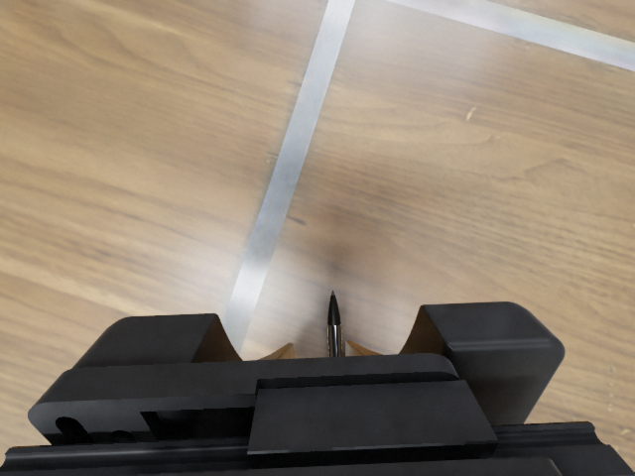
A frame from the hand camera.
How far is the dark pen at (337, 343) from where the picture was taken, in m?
around 0.154 metres

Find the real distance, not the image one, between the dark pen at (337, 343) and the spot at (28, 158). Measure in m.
around 0.223 metres

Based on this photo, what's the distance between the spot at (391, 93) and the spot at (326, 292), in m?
around 0.131 metres

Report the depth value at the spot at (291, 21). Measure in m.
around 0.168 metres

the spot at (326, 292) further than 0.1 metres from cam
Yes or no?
yes

